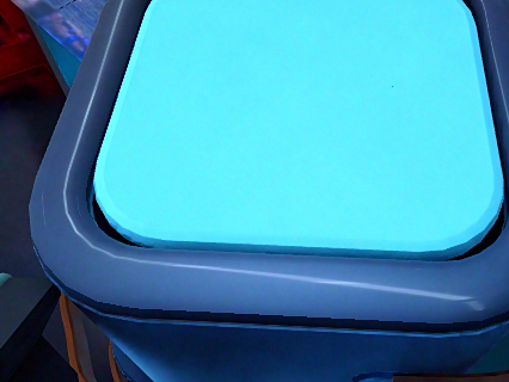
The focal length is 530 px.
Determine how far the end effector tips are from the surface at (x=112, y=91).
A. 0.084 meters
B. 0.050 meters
B

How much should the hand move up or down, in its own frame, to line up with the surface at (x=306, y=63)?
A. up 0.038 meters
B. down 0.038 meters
A

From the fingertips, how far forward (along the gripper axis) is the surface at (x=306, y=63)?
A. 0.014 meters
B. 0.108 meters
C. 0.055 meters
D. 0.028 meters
A

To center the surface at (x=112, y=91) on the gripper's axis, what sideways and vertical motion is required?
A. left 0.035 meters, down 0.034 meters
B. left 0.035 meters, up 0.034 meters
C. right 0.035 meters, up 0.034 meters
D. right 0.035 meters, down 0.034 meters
B

